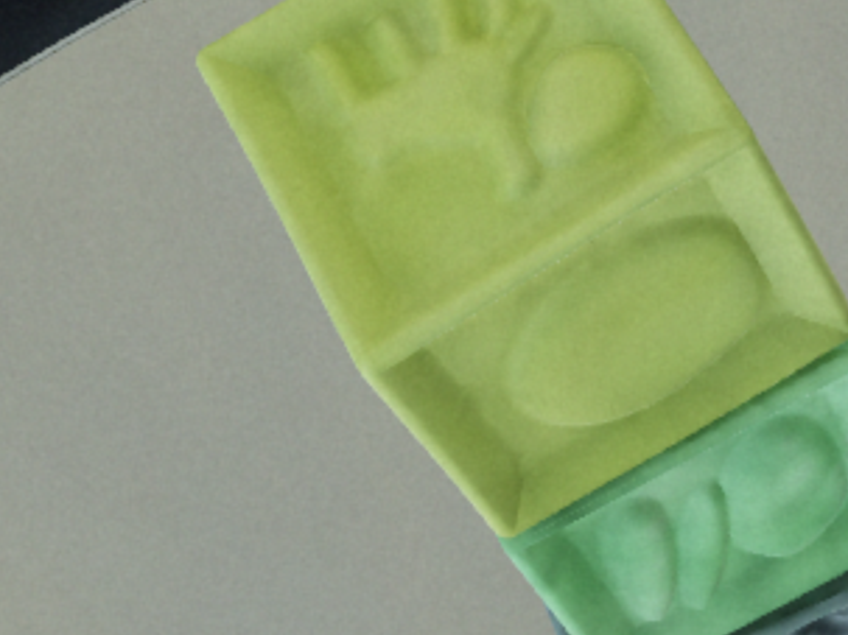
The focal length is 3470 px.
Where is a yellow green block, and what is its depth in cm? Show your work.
Position in the image: (575, 269)
Edges: (330, 313), (716, 77)
Apparent size = √((716 − 330)² + (313 − 77)²) = 452 px
True size ≈ 5.3 cm
Depth = focal length × true size / apparent size = 3470 × 5.3 / 452 = 40.7 cm
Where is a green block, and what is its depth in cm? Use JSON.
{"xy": [779, 485], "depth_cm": 46.1}
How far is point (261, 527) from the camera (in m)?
0.706
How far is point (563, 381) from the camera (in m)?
0.425
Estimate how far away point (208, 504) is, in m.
0.712
